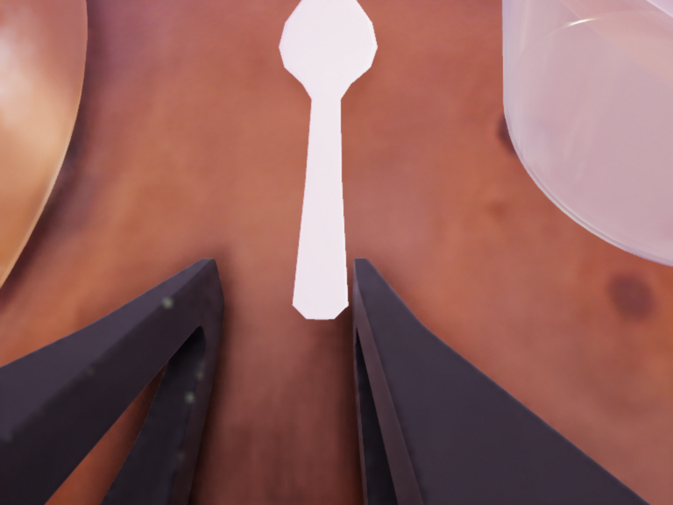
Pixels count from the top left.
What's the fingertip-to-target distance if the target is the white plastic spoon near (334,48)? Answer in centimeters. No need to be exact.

The gap is 8 cm.

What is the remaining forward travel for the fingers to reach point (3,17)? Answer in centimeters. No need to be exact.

Point (3,17) is 3 cm ahead.

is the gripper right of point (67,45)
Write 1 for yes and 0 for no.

1

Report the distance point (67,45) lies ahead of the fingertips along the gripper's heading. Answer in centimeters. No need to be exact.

Roughly 5 cm ahead of the tips.

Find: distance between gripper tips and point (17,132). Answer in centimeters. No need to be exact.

It's 7 cm.

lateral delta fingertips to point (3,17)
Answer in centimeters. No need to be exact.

Estimate: 6 cm to the left.

